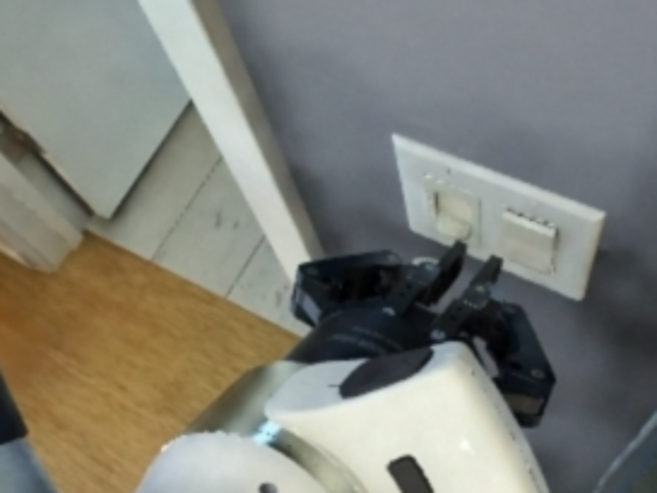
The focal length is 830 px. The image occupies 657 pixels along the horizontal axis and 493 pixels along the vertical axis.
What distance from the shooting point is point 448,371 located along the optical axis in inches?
9.93

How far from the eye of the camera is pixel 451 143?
41.6 centimetres

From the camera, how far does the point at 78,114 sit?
1.632 metres

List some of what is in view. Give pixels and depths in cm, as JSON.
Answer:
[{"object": "switch plate", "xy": [470, 188], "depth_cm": 43.9}, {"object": "rocker switch", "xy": [521, 246], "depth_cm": 46.8}]

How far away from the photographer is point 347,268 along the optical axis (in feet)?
1.359

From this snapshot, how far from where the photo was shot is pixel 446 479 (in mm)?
260

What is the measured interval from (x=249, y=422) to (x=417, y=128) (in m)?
0.201

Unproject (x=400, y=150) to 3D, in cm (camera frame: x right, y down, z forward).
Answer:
(3.9, -5.2, 44.1)

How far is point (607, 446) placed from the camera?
2.519 feet

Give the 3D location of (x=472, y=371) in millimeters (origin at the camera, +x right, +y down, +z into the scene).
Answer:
(44, 38, 257)

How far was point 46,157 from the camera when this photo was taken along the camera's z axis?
1637mm

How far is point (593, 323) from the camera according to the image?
0.531m
